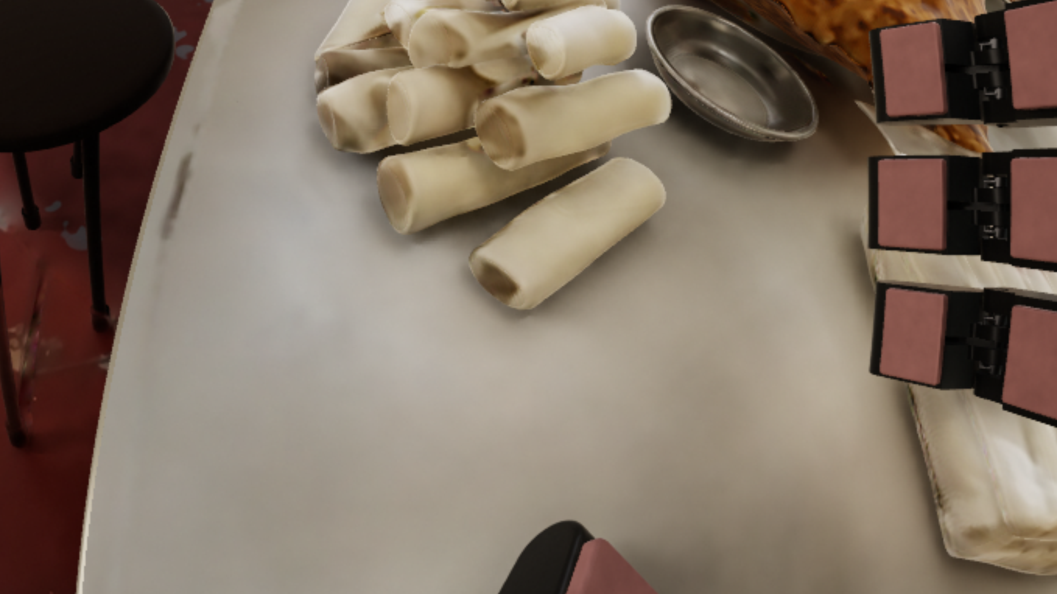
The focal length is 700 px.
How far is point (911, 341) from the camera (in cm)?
16.1
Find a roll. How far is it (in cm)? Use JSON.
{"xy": [531, 246], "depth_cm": 19.0}
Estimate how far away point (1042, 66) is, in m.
0.11
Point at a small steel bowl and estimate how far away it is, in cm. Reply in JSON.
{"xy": [691, 42], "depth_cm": 30.6}
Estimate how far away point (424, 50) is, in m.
0.19
